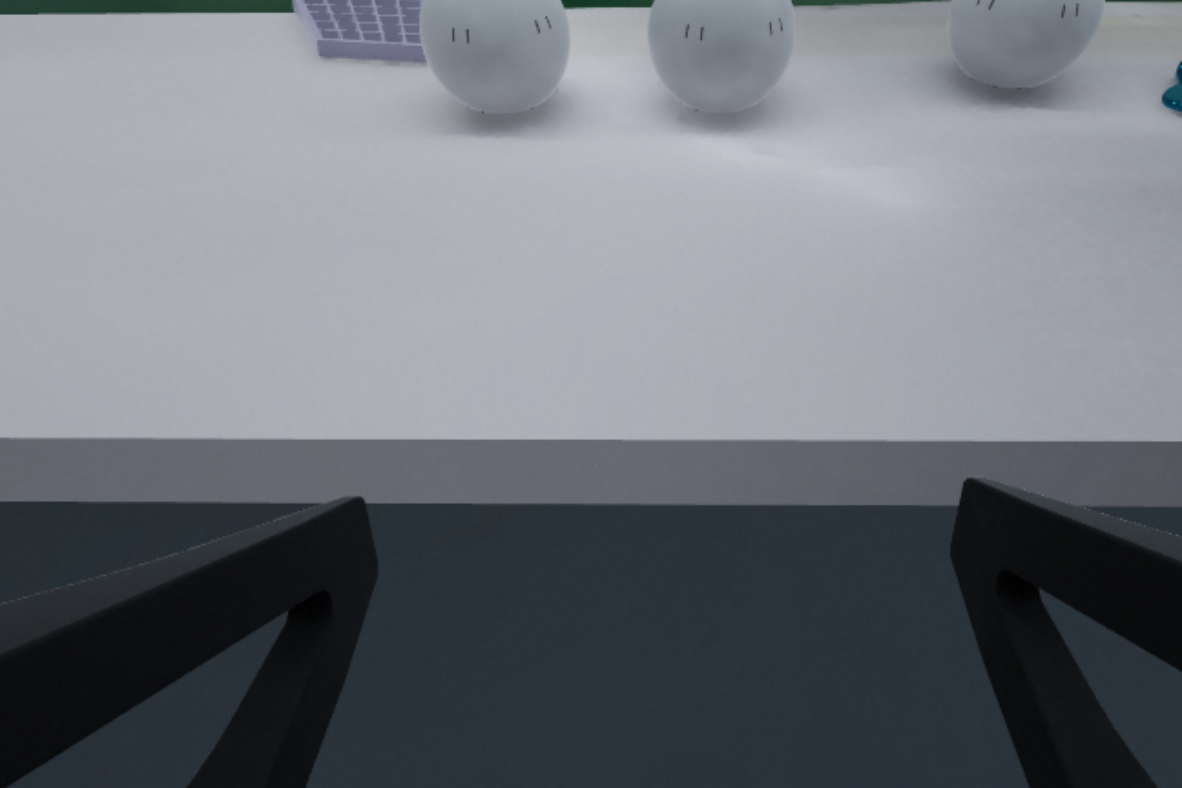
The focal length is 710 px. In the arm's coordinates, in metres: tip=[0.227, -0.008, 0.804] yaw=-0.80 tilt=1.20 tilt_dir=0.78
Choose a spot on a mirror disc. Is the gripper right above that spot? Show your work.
Mirror disc: at (1177, 97)
Where the gripper would land: below the picture
Gap right in the picture ≈ 0.232 m
Gap up in the picture ≈ 0.262 m
Picture right, in the arm's axes = (cos(yaw), sin(yaw)) = (cos(-0.80), sin(-0.80)) = (0.697, -0.717)
Picture up, in the arm's axes = (-sin(yaw), cos(yaw)) = (0.717, 0.697)
Move = gap right × picture right + gap up × picture up = 0.232 × (0.697, -0.717) + 0.262 × (0.717, 0.697) = (0.350, 0.016) m
New position = tip + move = (0.227, -0.008) + (0.350, 0.016) = (0.577, 0.008) m
Length of the move = √(0.350² + 0.016²) = 0.350 m
Lined up (within 0.02 m)? 0.350 ≥ 0.02, so no
